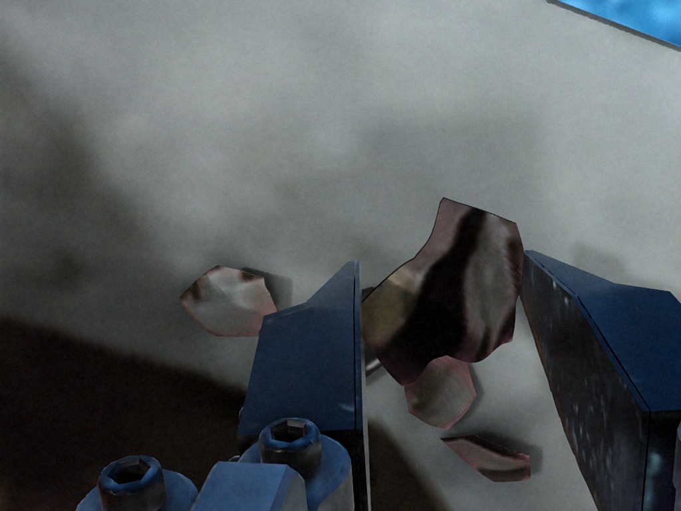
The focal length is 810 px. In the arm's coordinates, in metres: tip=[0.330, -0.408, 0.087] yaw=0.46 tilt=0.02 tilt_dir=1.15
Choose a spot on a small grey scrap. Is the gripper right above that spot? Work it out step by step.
Small grey scrap: pixel (240, 292)
Spot straight below the gripper: (405, 164)
Gap right in the picture ≈ -0.044 m
Gap up in the picture ≈ -0.028 m
Picture right, in the arm's axes = (cos(yaw), sin(yaw)) = (cos(0.46), sin(0.46)) = (0.896, 0.444)
Picture up, in the arm's axes = (-sin(yaw), cos(yaw)) = (-0.444, 0.896)
Move = gap right · picture right + gap up · picture up = -0.044 · (0.896, 0.444) + (-0.028) · (-0.444, 0.896) = (-0.027, -0.045) m
New position = tip + move = (0.330, -0.408) + (-0.027, -0.045) = (0.303, -0.453) m
Distance to move = √((-0.027)² + (-0.045)²) = 0.052 m
Lined up (within 0.02 m)? 0.052 ≥ 0.02, so no
